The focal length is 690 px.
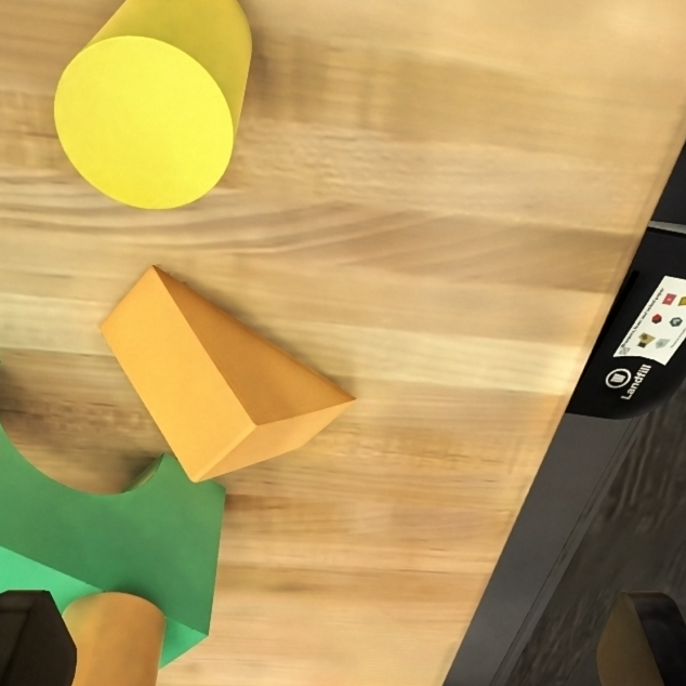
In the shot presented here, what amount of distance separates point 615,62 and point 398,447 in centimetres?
18.1

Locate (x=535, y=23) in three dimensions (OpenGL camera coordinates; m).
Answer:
(0.059, 0.098, -0.210)

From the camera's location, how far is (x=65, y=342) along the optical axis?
275 mm

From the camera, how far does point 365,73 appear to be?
0.217m

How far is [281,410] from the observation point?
25.3cm

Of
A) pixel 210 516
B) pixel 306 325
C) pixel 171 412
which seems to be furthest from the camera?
pixel 210 516

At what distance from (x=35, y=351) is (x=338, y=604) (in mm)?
222

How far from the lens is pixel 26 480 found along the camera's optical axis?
0.254 metres

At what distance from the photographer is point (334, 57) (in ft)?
0.702

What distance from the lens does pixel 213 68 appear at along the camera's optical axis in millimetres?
147

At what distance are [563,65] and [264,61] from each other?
0.094 meters

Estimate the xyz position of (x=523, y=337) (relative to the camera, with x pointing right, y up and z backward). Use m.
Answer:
(0.074, 0.002, -0.283)

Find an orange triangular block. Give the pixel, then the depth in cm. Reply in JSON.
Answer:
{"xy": [214, 365], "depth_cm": 24.2}

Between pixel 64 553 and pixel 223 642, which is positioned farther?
pixel 223 642

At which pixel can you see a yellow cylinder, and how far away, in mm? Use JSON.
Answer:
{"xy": [121, 115], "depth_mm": 147}

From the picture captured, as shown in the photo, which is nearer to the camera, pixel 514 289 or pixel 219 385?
pixel 219 385

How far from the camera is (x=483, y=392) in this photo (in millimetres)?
300

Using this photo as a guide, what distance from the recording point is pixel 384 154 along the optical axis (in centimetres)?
23.3

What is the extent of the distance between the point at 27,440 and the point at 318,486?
13.4cm
